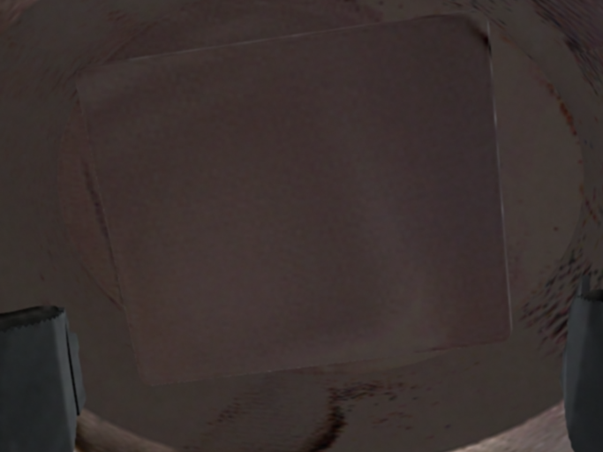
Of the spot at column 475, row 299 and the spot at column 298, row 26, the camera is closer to the spot at column 475, row 299.
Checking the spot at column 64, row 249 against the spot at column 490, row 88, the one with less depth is the spot at column 490, row 88.
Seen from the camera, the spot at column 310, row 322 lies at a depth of 0.185 meters.
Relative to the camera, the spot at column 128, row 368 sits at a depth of 0.207 meters.
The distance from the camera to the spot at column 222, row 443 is 0.189 meters.
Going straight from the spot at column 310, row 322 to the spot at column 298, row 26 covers 0.096 meters.
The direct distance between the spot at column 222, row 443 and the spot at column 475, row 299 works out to 0.083 meters.
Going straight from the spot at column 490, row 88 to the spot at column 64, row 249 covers 0.147 meters.
